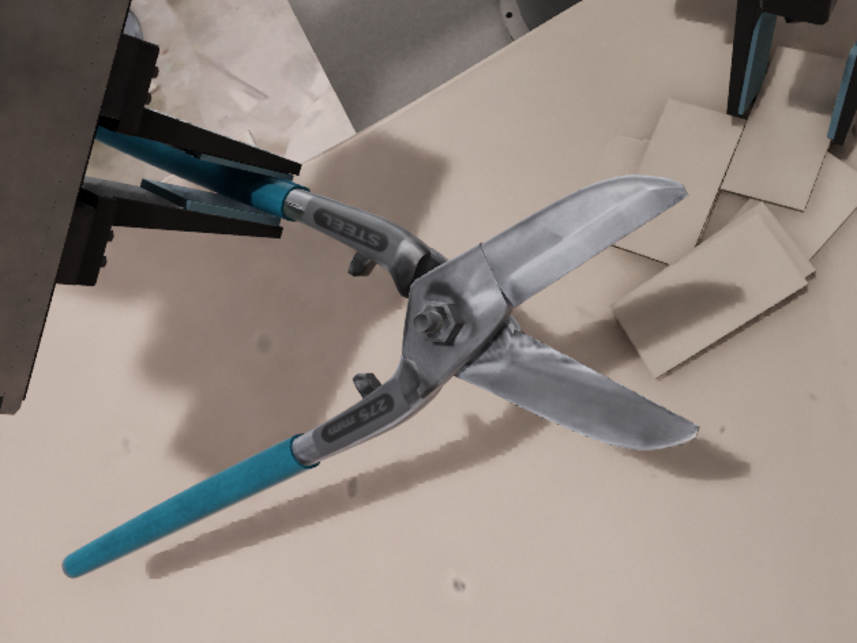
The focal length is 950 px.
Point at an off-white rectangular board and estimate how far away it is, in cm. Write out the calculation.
Location: (799, 153)
Opposite edges: (750, 112), (830, 142)
Size in pixels = √((830 − 750)² + (142 − 112)²) = 85 px
Real size ≈ 3.7 cm
Distance = focal length × real size / size in pixels = 950 × 3.7 / 85 = 41.4 cm
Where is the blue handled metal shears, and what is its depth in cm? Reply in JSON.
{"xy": [537, 378], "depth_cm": 29.1}
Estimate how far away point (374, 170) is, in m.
0.45
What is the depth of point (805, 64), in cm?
41.0
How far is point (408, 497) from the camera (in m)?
0.40
